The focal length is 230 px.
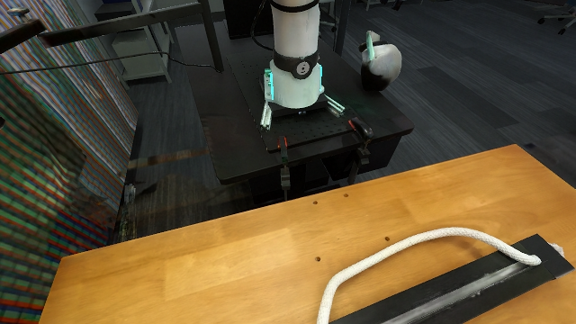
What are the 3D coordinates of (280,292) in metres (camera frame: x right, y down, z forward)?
(-0.015, 0.248, 0.434)

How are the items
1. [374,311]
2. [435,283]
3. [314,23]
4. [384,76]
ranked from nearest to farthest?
1. [374,311]
2. [435,283]
3. [314,23]
4. [384,76]

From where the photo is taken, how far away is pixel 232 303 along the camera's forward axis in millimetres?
423

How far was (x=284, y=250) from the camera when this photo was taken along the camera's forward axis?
48.4 centimetres

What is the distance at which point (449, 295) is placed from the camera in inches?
15.14

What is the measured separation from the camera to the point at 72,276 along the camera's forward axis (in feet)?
1.499

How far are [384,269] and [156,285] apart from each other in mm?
452

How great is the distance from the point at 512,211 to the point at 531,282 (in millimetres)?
206

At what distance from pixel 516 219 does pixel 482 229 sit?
92 millimetres

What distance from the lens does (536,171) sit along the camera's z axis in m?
0.611

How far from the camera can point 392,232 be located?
50.6cm

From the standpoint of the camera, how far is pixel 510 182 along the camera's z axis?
1.933ft

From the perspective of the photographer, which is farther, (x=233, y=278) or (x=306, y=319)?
(x=233, y=278)

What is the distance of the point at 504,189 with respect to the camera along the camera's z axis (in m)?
0.575

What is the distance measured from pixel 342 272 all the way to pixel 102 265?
48.6 cm

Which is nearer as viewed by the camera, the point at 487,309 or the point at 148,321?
the point at 487,309

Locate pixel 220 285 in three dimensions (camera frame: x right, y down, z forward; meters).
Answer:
(-0.130, 0.240, 0.442)
